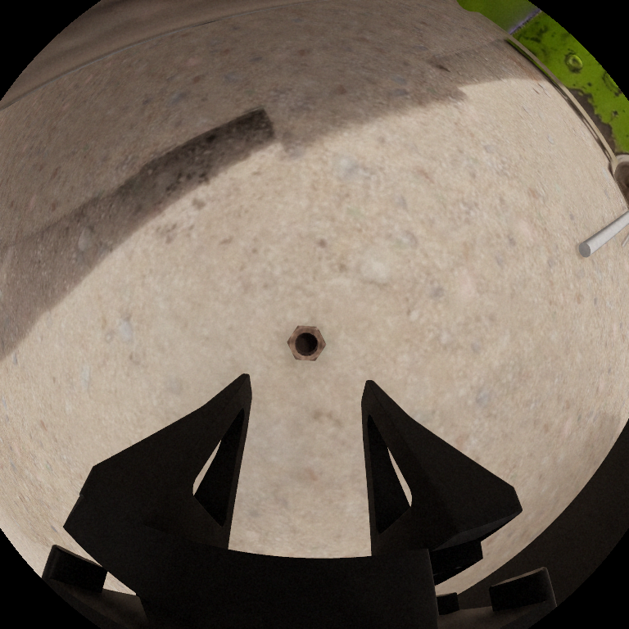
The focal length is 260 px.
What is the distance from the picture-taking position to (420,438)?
62 millimetres

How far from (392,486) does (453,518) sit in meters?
0.054

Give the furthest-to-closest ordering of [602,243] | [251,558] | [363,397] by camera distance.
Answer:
[602,243] > [363,397] > [251,558]

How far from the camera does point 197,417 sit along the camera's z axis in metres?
0.066

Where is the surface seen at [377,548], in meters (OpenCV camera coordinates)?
(0.022, 0.083, 0.065)

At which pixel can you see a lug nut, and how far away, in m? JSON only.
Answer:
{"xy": [305, 344], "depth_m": 0.152}

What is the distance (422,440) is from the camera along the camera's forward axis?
0.061m

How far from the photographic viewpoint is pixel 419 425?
6.9 cm

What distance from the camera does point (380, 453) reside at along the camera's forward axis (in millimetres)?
89

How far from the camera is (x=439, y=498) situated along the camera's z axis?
0.039m

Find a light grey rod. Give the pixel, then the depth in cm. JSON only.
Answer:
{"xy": [598, 241], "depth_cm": 14.6}

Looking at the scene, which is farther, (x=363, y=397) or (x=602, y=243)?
(x=602, y=243)

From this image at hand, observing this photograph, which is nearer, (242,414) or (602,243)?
(242,414)

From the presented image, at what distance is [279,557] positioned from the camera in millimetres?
28

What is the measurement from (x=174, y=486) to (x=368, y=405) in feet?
0.252

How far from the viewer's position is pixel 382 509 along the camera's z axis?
0.075m

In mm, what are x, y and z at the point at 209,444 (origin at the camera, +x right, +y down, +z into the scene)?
(-29, 36, 62)

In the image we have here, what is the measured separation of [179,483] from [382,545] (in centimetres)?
6.8
